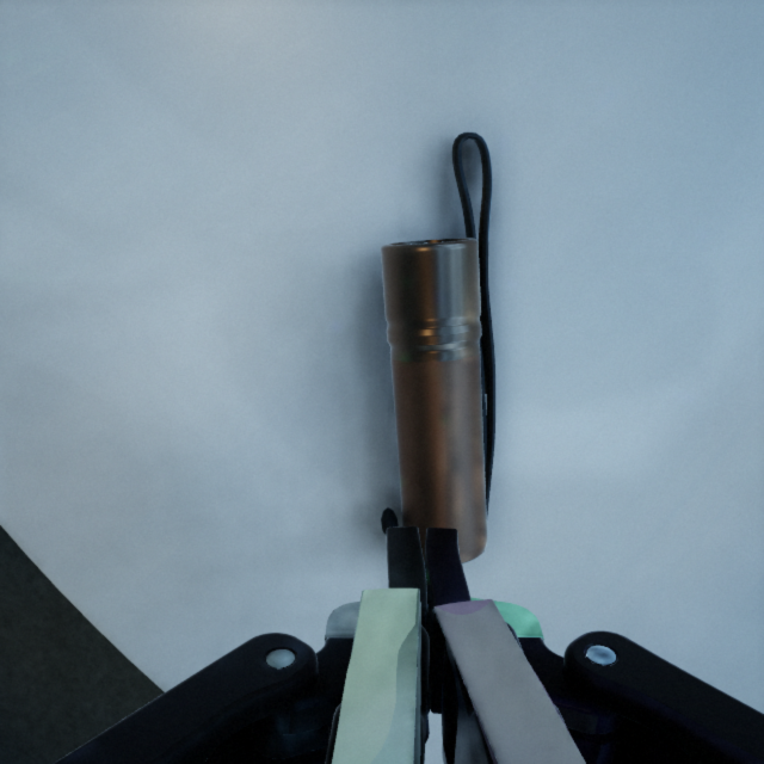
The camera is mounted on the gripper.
If I'm looking through this camera, how far away is the flashlight at (443, 447)?
1. 211 millimeters
2. 378 millimeters
1
Robot self-check: advance 30 millimeters in gripper direction; still short of the surface at (207, 129)?
1. No
2. Yes
2
Sideways and up-down adjustment to point the claw at the flashlight at (443, 447), in millimeters?
Right by 7 millimeters, then up by 14 millimeters.
The surface at (639, 410): lateral and vertical shift needed to align the TCP?
1. right by 68 millimeters, then up by 17 millimeters
2. left by 68 millimeters, then up by 17 millimeters
1
